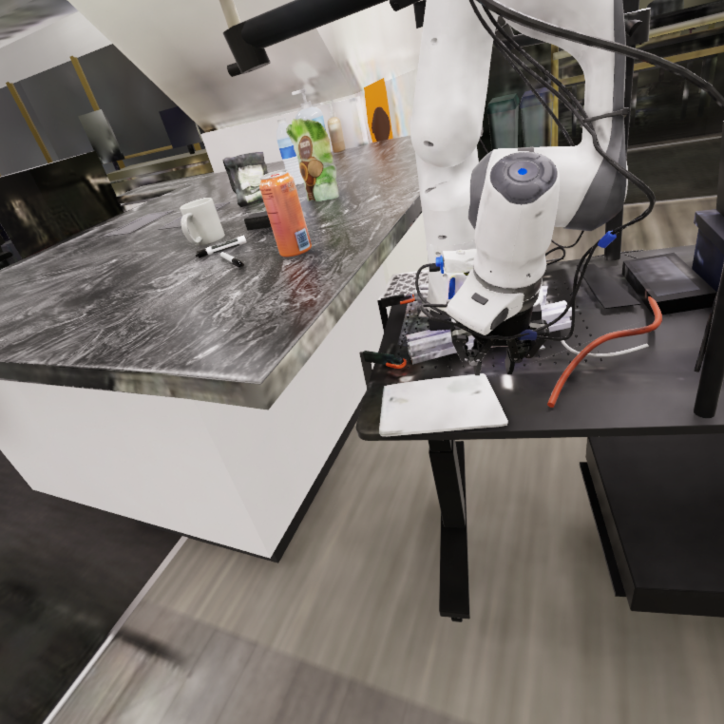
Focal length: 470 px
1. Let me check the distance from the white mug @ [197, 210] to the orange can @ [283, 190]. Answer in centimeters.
Roughly 37.2 cm
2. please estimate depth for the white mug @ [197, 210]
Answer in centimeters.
Roughly 111.5 cm
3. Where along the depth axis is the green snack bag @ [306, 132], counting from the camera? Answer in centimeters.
Roughly 119.3 cm
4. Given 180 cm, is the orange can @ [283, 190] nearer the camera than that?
Yes
